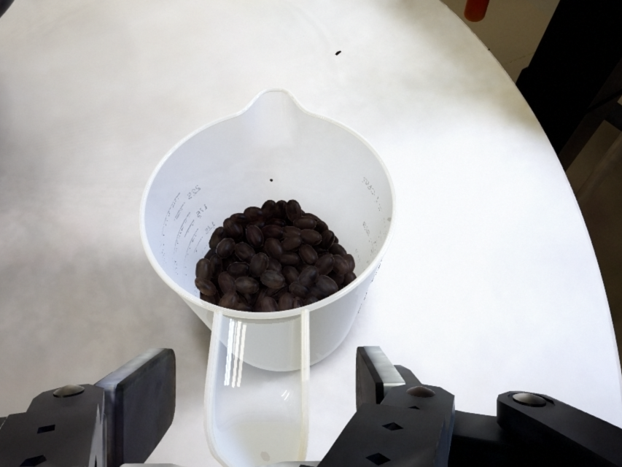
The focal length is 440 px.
By my estimate, point (547, 352) is 201 mm from the camera.
The estimated depth of point (87, 252) from the camera is 231 mm.
The camera is separated from the beans at (299, 250) by 197 mm.
The measuring jug at (261, 168) lies at roughly 188 mm from the camera.
Between point (291, 85) and point (431, 379), the more distant from the lens is point (291, 85).
The camera sees point (216, 105) at a depth of 289 mm.
Of the two, point (549, 370) and point (52, 150), the one nearest the camera is point (549, 370).
